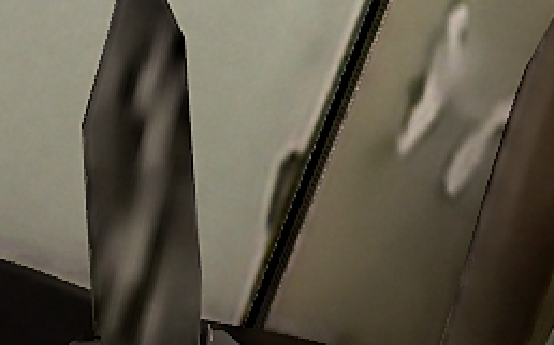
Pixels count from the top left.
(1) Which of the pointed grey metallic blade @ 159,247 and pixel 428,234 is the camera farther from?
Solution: Pixel 428,234
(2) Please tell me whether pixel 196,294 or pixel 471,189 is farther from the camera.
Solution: Pixel 471,189
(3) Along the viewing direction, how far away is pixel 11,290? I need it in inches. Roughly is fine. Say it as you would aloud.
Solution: Twelve inches
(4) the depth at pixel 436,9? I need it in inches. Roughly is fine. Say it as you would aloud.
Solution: Thirteen inches
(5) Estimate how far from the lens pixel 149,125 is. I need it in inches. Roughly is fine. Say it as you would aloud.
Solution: Six inches
